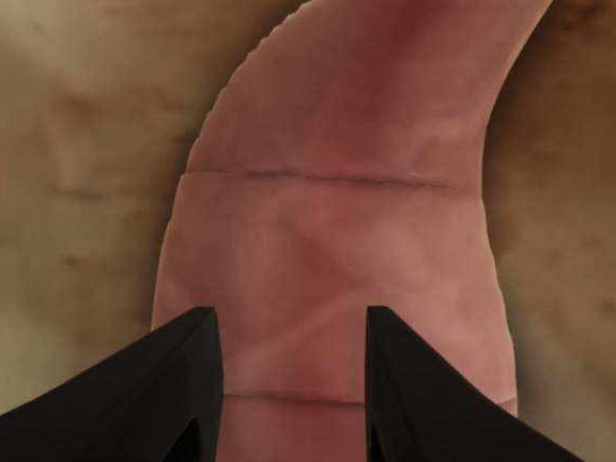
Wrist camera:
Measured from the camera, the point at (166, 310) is 5.4 inches away.
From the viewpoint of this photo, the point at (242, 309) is 5.0 inches away.
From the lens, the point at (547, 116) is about 6.1 inches away.
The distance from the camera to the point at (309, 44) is 5.1 inches.
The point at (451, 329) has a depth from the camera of 5.0 inches.
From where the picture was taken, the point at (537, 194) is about 6.1 inches away.
